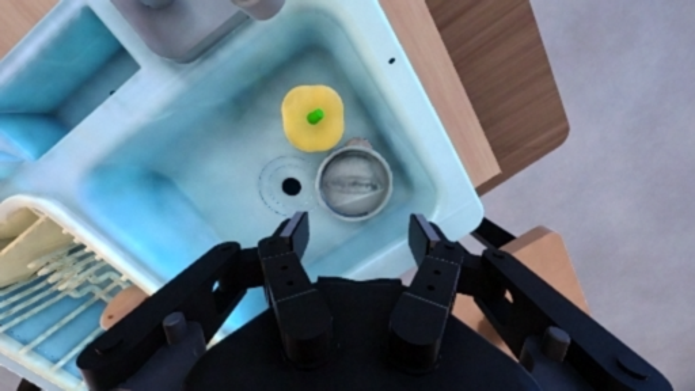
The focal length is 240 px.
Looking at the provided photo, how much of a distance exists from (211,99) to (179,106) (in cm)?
2.2

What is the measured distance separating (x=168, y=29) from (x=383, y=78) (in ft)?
0.391

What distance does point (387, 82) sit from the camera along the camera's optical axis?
15.1 centimetres

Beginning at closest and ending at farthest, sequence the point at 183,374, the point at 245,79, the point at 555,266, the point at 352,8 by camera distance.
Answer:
the point at 183,374, the point at 352,8, the point at 245,79, the point at 555,266

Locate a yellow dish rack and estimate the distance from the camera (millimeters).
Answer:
(40,221), 156 millimeters

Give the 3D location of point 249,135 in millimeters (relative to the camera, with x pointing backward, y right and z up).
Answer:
(-206, -85, 52)

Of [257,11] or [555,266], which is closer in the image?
[257,11]

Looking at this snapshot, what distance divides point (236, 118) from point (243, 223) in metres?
0.097

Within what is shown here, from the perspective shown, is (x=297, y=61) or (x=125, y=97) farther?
(x=297, y=61)

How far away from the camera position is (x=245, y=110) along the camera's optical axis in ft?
0.652

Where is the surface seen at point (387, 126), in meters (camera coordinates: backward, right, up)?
(-0.187, 0.031, 0.054)

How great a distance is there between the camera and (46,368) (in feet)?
0.627

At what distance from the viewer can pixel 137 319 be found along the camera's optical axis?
2.65 inches

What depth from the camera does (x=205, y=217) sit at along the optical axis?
0.225 metres

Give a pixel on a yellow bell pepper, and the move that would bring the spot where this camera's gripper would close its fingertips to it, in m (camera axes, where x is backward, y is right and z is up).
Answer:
[312,122], offset (0.003, -0.029, 0.066)

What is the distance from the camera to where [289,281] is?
76mm

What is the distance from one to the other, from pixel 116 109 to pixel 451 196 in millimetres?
227

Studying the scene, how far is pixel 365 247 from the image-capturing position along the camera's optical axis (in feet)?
0.688

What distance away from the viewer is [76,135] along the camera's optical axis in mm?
146
